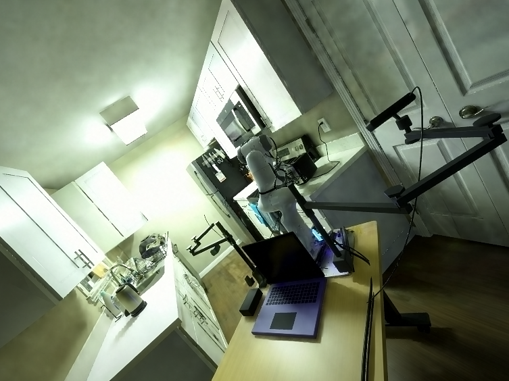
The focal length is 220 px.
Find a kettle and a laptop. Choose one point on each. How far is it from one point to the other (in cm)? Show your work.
Kettle: at (130, 292), depth ≈ 166.0 cm
Laptop: at (293, 278), depth ≈ 112.7 cm
Difference in the image plane ≈ 113.1 cm
Depth difference = 166.0 - 112.7 = 53.3 cm
Straight-line distance = √(difference in the image plane² + depth difference²) = √(113.1² + 53.3²) = 125.0 cm
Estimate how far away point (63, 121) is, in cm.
173.9
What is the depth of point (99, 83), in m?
1.607
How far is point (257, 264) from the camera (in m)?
1.195
